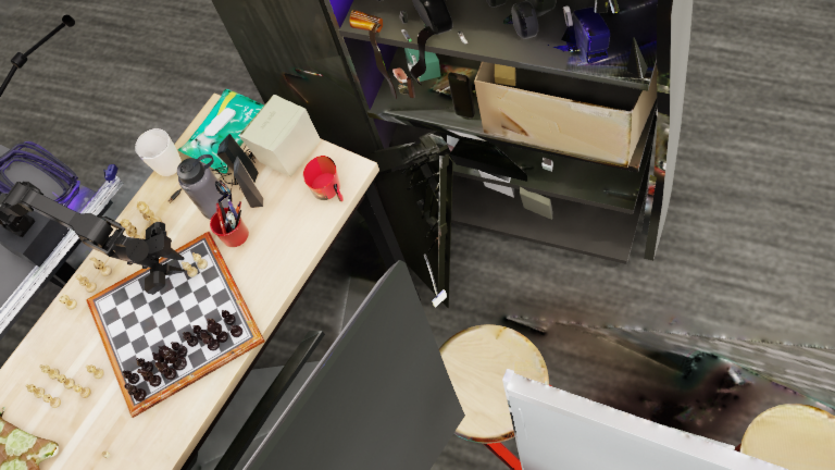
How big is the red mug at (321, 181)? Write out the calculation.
Physical size ≈ 11.8 cm
Opposite edges: (316, 157), (326, 199)
Size in pixels = √((326 - 316)² + (199 - 157)²) = 43 px
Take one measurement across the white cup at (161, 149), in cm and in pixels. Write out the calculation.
Physical size ≈ 9.5 cm
Opposite edges: (147, 164), (171, 140)
Size in pixels = √((171 - 147)² + (164 - 140)²) = 34 px
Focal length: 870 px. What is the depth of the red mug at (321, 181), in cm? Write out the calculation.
Depth = focal length × physical size / size in pixels = 870 × 11.8 / 43 = 238.7 cm
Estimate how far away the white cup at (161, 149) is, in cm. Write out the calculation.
Depth = focal length × physical size / size in pixels = 870 × 9.5 / 34 = 243.1 cm
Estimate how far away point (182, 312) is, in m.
2.292
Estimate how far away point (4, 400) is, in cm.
228.0
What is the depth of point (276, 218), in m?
2.402
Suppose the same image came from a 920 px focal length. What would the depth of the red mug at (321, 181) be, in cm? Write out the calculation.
Depth = focal length × physical size / size in pixels = 920 × 11.8 / 43 = 252.5 cm
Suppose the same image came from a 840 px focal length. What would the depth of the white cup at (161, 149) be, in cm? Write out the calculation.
Depth = focal length × physical size / size in pixels = 840 × 9.5 / 34 = 234.7 cm
